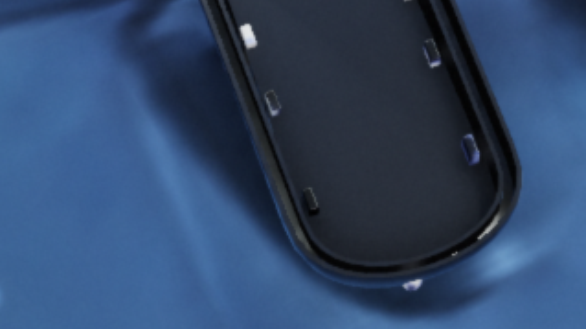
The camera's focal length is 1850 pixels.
> Need depth of the black plastic component at (333,100) from the camera. Roughly is fine.
approximately 43 centimeters
> Is pixel (383,114) nearer than 33 centimeters to the camera or not?
no
> I need to know: is pixel (338,70) over 20 centimeters from the camera?
yes
> Depth reading at pixel (348,100)? Roughly is fine.
approximately 43 centimeters
> From where this photo was taken, how far away is pixel (327,98)? Roughly is fine.
approximately 43 centimeters
> What distance separates pixel (370,188) from the camera? Roughly is fine.
approximately 42 centimeters
